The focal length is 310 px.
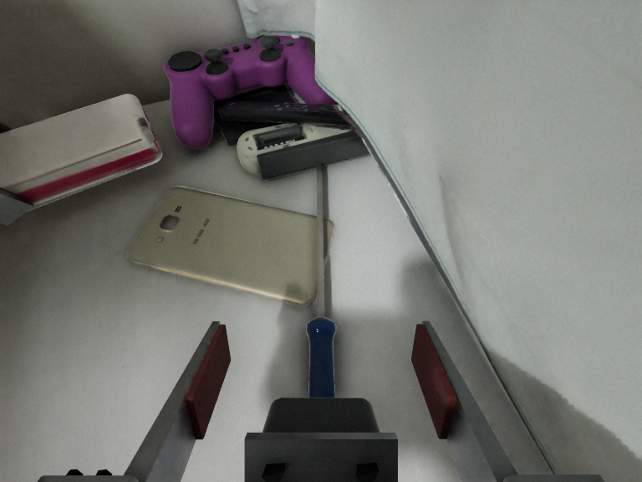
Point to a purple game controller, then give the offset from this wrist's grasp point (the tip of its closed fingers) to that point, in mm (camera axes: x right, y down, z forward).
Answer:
(233,75), offset (-83, -208, 141)

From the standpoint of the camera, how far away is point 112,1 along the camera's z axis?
0.261 m

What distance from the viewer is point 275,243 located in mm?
241

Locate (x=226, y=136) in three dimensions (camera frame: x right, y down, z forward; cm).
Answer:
(-9.0, -10.0, 29.6)

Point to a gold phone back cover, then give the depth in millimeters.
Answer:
[233,238], 244 millimeters

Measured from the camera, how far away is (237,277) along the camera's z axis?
22.7 cm

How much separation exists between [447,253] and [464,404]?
0.265ft

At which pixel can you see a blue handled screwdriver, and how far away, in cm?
[319,387], 17.6 cm

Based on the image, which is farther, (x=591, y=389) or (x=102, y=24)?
(x=102, y=24)

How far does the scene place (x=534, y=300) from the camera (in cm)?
11.7

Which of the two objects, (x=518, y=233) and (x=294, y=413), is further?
(x=518, y=233)

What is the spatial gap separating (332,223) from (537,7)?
18.0cm

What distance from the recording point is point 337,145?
268mm

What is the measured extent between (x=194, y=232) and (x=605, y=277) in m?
0.242

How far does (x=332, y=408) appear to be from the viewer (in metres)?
0.067

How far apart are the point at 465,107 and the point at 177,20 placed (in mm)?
295

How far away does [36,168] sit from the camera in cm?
22.2

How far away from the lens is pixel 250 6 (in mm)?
292

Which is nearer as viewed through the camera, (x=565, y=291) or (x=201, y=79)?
(x=565, y=291)

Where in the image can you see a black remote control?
[298,109]

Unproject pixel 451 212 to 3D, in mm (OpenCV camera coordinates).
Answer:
(65, -14, 154)
